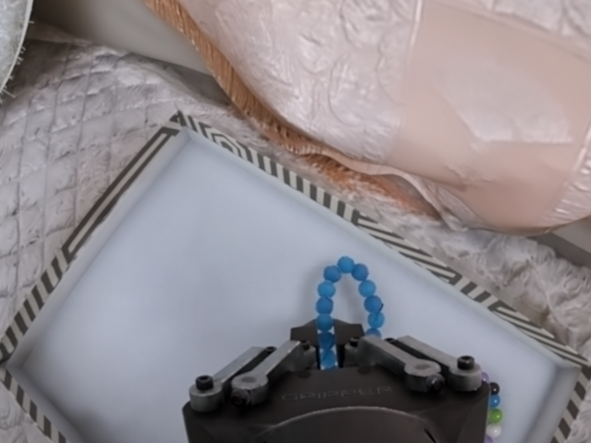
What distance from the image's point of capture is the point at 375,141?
0.237m

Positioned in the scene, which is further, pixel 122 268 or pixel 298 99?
pixel 122 268

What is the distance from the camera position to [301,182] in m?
0.270

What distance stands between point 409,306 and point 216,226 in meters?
0.143

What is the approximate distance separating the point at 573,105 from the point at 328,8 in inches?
5.58

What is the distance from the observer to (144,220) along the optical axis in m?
0.302

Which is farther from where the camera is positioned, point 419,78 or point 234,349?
point 234,349

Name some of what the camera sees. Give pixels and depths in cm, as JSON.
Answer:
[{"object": "blue beaded bracelet", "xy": [367, 287], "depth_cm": 23.3}]

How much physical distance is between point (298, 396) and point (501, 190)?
16.4 cm

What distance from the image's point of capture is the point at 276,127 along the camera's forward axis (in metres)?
0.310

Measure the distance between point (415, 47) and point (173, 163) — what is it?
0.200 m

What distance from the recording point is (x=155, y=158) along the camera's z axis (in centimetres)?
30.0

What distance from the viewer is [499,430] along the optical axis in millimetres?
224

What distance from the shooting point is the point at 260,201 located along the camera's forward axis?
0.990 ft

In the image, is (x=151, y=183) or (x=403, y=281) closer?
(x=403, y=281)

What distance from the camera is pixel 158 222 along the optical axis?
0.986ft

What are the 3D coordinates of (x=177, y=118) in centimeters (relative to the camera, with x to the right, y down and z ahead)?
(-8.6, -7.5, 29.8)

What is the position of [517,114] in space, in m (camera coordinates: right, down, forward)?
(0.106, -0.052, 0.181)
